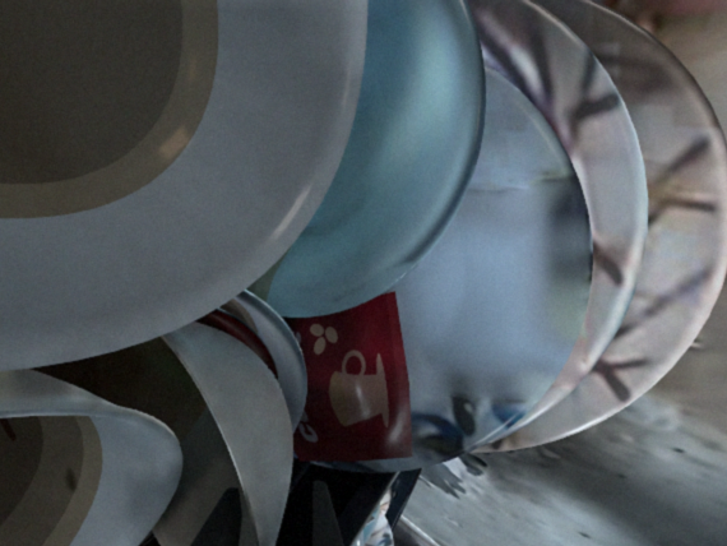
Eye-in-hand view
How far away is the twig pattern plate @ (615, 152) from the hand's fingertips?
Answer:
16.9 centimetres.
Robot, how far are your fingertips from the bowl @ (75, 280)?
Answer:
8.0 centimetres.
Does the ray from the fingers go within 2 centimetres of the spot at pixel (371, 324)? Answer yes or no.
Answer:
No.
